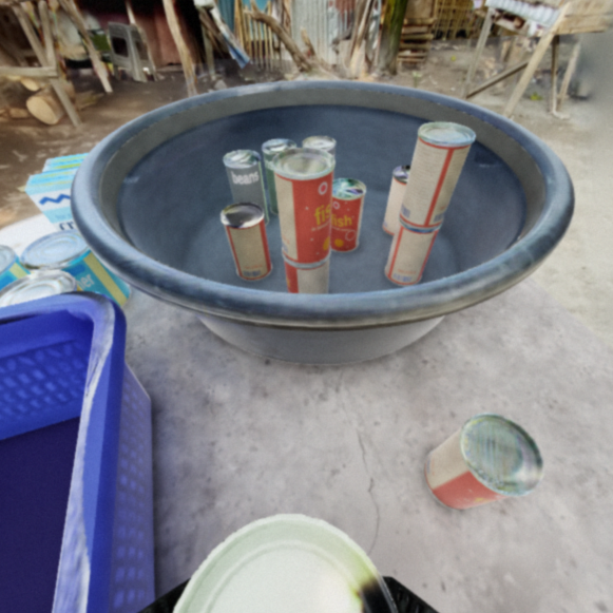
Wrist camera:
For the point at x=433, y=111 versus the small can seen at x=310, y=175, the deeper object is the point at x=433, y=111.
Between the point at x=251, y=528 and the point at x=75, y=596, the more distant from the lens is the point at x=75, y=596.
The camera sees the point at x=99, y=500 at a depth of 14.6 cm.
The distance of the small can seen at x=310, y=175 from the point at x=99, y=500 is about 23.8 cm.
